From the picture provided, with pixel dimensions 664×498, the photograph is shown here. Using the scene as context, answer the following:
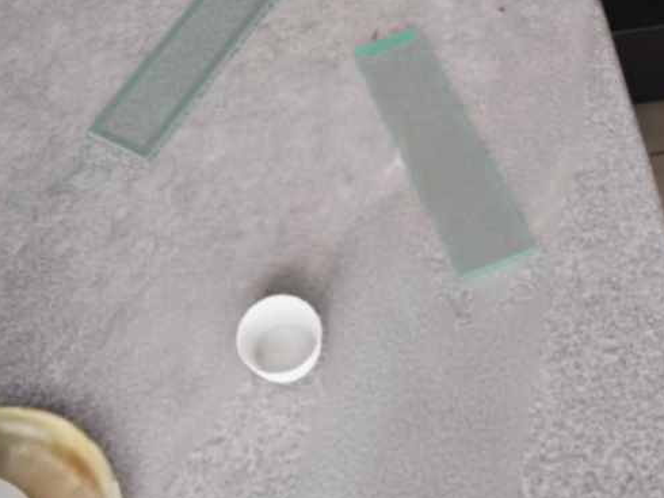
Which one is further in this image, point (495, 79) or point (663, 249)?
point (495, 79)

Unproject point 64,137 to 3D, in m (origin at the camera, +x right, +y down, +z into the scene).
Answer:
(-0.222, -0.094, 0.851)

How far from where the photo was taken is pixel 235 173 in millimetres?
818

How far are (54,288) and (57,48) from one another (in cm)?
23.5

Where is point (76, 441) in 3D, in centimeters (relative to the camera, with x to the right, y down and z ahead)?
(-17.2, 12.9, 71.4)

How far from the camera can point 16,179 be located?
837mm

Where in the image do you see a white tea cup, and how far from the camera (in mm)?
(281,330), 745 mm

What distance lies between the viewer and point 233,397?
73.5 cm

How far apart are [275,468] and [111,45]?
16.04 inches

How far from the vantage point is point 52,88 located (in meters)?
0.88

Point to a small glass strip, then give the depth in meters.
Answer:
[159,89], 0.856 meters

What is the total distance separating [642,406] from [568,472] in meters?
0.07

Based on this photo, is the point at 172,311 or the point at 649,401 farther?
the point at 172,311

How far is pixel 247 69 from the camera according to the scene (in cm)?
86.3

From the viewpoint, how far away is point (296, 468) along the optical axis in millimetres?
708

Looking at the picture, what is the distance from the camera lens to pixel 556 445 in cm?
69.4

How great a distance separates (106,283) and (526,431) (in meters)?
0.33

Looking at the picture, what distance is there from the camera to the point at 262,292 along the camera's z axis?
0.77 m

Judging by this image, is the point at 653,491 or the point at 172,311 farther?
the point at 172,311
